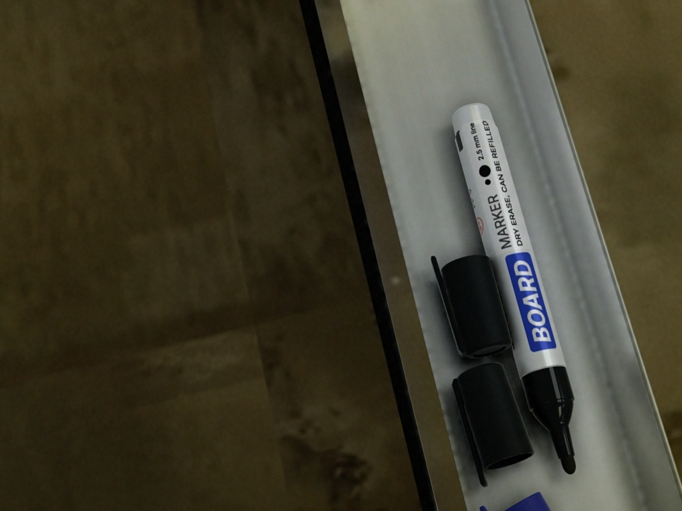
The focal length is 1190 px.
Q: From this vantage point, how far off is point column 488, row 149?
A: 397 mm
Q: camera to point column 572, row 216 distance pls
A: 395 mm
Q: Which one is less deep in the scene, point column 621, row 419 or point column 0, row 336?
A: point column 621, row 419
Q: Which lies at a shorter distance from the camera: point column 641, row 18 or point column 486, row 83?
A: point column 486, row 83
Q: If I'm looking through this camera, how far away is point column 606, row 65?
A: 1327 mm
